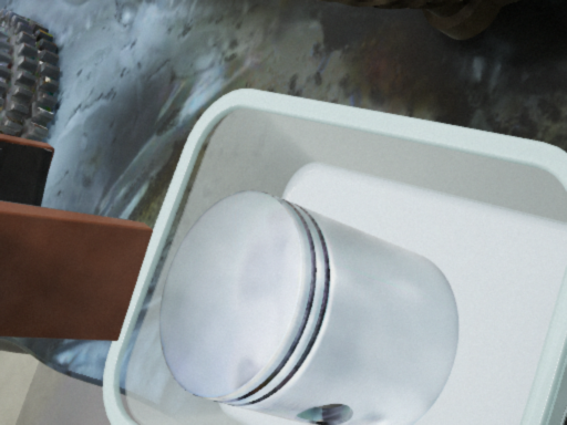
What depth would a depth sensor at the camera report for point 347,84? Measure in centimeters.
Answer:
~40.2 centimeters
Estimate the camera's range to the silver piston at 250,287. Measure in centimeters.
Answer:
~30.3 centimeters
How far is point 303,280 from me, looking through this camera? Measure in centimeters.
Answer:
~29.4 centimeters
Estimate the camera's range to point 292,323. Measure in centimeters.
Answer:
~29.2 centimeters
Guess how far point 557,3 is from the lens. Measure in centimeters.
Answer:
~34.5 centimeters
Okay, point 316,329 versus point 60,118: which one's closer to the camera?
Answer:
point 316,329
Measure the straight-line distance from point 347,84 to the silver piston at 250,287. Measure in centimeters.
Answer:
~12.0 centimeters
